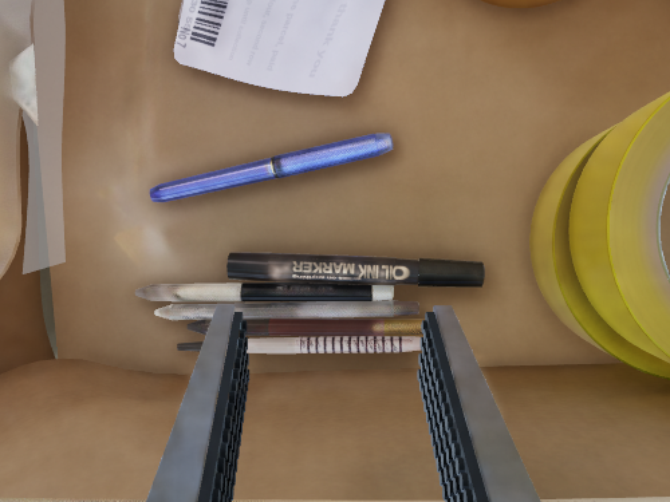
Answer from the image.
Along the viewing direction, how far away is the blue pen at column 299, row 165?
Answer: 37.2 centimeters.
How far does the camera sit from the black marker at column 322, row 267?
Answer: 36.5 centimeters.
Along the viewing direction, how far away is the grey pen at column 311, row 308?
Answer: 37.3 centimeters.
Does the brown pen at column 259, row 329 appear closer to the camera than the yellow tape roll at column 634, row 311 in this picture? (yes/no)
Answer: No.
The point at column 272, row 109 vs the point at column 639, row 159: is the first one nearer the camera? (yes/no)
Answer: No.
Is the point at column 560, row 283 located more distant from the camera compared to the point at column 484, row 36? (yes/no)
Answer: No.
Find the distance between the point at column 370, row 439 and the camera.
Answer: 25.1 centimeters.
